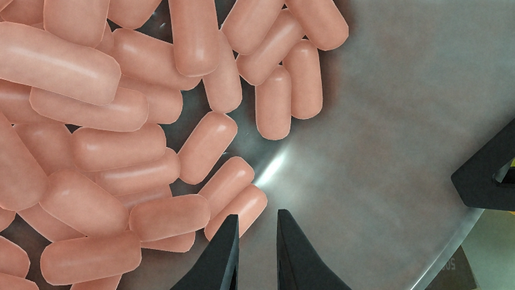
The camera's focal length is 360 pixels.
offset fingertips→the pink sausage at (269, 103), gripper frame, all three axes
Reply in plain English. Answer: It needs 0.01m to the right, 0.00m up and 0.08m forward.
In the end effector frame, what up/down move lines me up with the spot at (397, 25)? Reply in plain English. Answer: A correction of 0.04m up.
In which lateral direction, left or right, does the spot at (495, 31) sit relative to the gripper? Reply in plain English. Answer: I'd say right.
